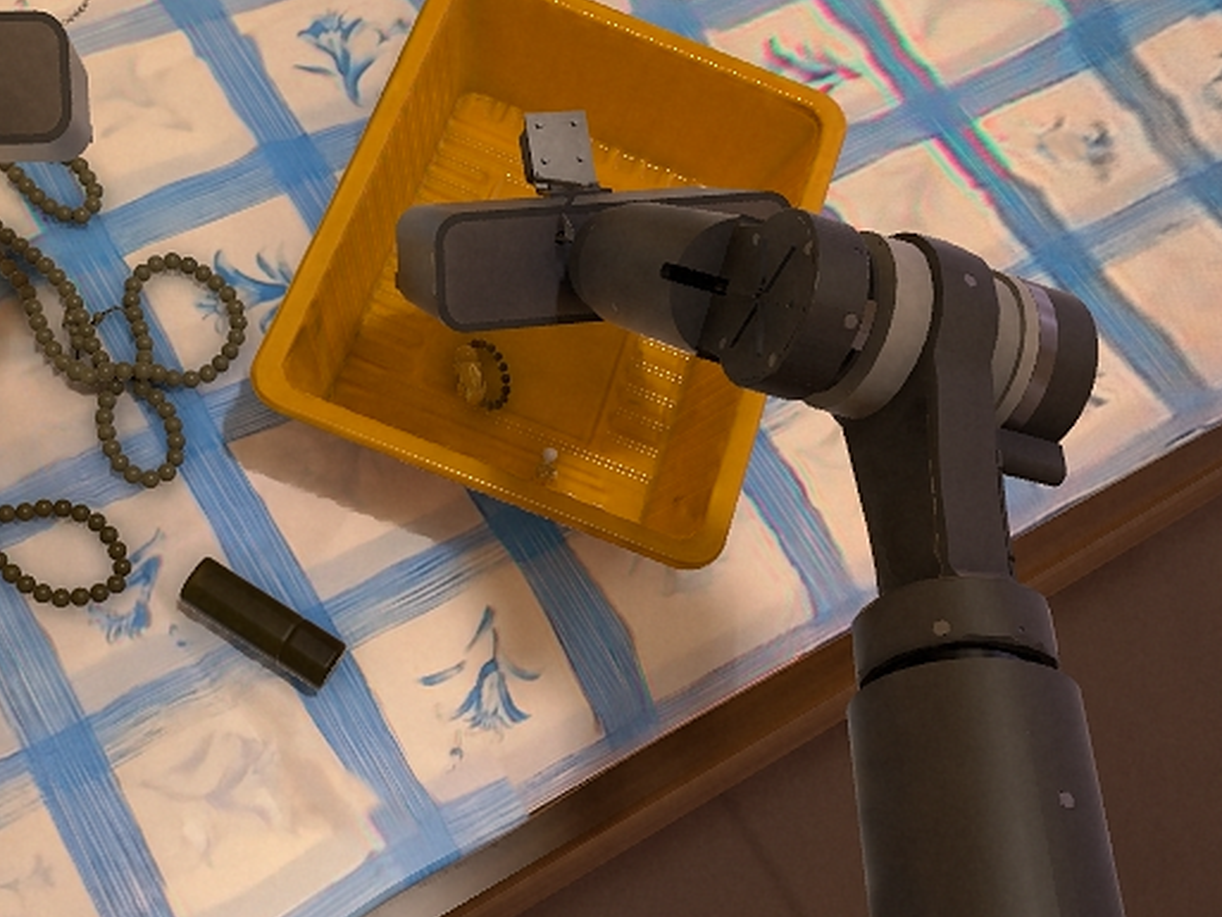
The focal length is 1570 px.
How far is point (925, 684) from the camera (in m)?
0.399
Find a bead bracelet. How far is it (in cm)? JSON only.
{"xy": [463, 367], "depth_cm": 75.3}
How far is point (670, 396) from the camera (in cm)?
77.2
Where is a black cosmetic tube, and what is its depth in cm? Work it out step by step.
Location: (227, 608)
Opposite edges: (190, 576), (286, 638)
Size in the image = sqrt((286 - 190)^2 + (638 - 576)^2) = 114 px
Physical size: about 4.9 cm
Distance = focal length * physical size / size in the image = 1570 * 4.9 / 114 = 67.5 cm
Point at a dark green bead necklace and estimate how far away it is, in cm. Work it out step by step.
Location: (144, 358)
Opposite edges: (55, 359), (197, 262)
Size in the image = sqrt((197 - 55)^2 + (359 - 262)^2) = 172 px
Physical size: about 8.5 cm
Distance = focal length * physical size / size in the image = 1570 * 8.5 / 172 = 77.6 cm
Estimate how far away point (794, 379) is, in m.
0.461
